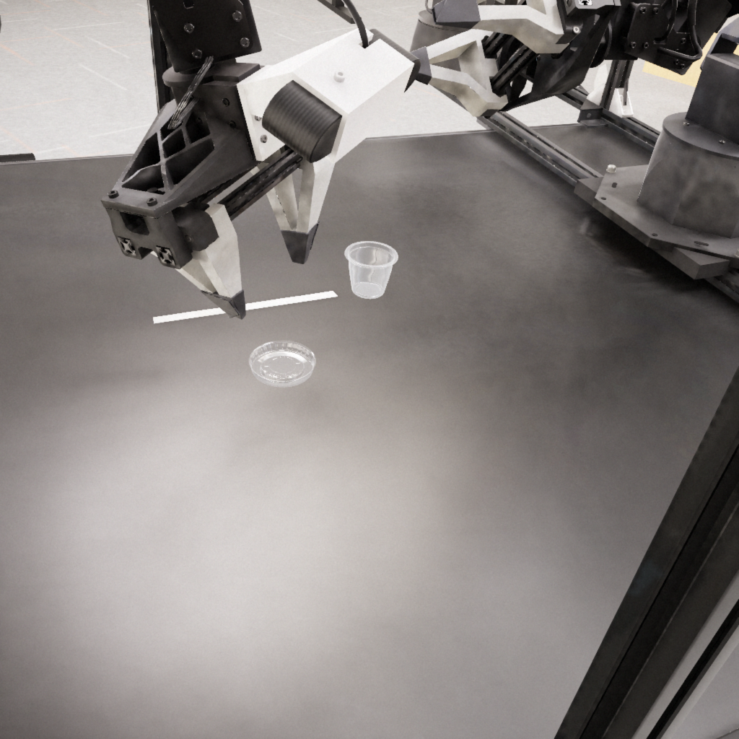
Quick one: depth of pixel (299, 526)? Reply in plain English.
Looks like 406 millimeters.

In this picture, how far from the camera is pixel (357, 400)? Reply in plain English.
The camera is 496 millimeters from pixel (357, 400).

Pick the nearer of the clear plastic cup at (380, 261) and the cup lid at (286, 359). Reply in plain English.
The cup lid is the nearer one.

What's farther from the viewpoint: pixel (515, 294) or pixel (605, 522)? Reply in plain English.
That would be pixel (515, 294).

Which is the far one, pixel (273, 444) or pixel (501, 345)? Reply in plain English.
It would be pixel (501, 345).

